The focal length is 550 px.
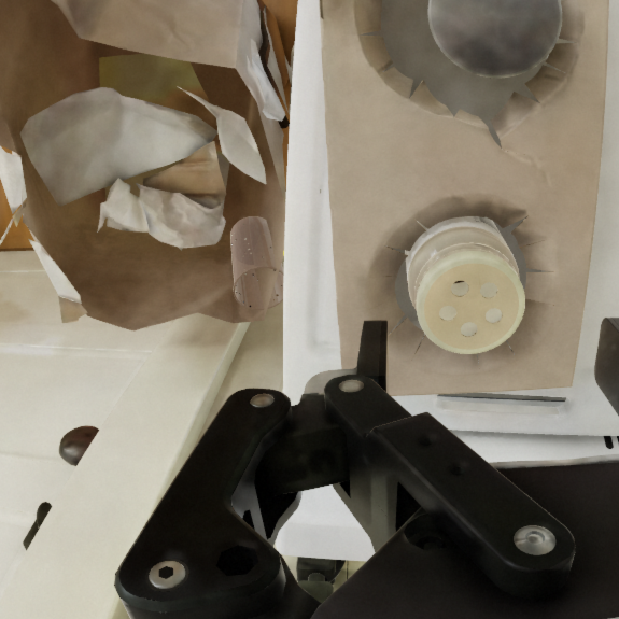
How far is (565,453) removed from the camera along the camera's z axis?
13.13 inches

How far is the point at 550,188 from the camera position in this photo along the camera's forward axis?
19.4 cm

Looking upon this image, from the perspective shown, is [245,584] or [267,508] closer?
[245,584]

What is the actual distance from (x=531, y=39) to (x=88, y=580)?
0.384m

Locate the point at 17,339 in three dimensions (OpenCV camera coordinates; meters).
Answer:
(-0.547, 0.051, 0.925)

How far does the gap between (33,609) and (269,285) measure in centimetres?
33.6

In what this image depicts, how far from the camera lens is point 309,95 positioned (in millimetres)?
264

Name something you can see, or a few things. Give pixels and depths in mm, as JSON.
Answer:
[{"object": "plastic cup", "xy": [258, 247], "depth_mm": 502}, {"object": "crumpled tissue", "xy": [152, 214], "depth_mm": 510}, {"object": "white paper", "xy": [103, 144], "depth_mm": 466}]

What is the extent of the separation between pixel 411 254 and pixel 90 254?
46.7 cm

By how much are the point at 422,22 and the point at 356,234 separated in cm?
12.0

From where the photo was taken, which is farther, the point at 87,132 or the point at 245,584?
the point at 87,132

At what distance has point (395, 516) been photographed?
0.090 meters

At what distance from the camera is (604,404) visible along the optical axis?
322 mm

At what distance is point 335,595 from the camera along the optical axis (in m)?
0.066

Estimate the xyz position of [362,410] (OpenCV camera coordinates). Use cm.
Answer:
(1.0, 2.0, 10.4)

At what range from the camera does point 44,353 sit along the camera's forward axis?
0.892m

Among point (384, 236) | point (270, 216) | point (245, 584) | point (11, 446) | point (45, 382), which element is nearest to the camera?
point (245, 584)

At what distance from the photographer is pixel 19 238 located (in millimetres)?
1394
